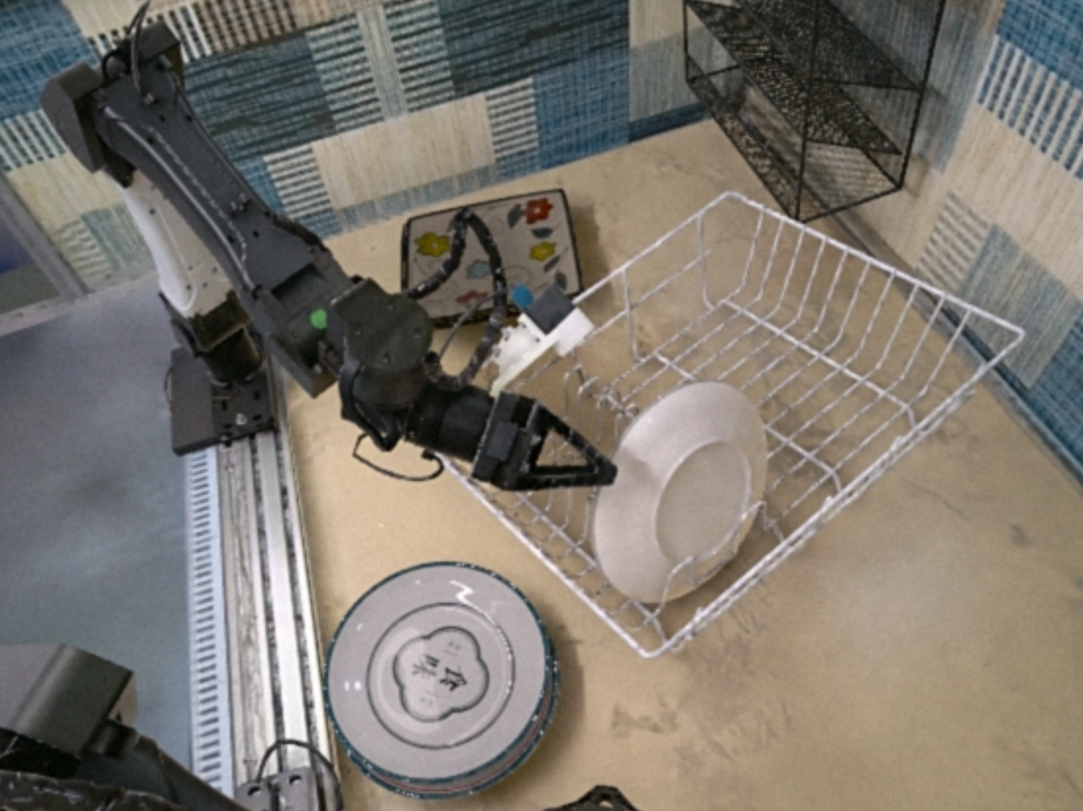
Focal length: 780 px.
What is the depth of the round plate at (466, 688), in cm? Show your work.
Physical span ≈ 19.8 cm
Opposite edges: (324, 673), (549, 673)
Apparent span = 549 - 324 = 225 px
Distance = focal length * physical span / apparent span = 780 * 19.8 / 225 = 68.6 cm
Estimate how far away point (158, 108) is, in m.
0.56
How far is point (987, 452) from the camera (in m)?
0.74
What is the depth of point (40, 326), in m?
1.14
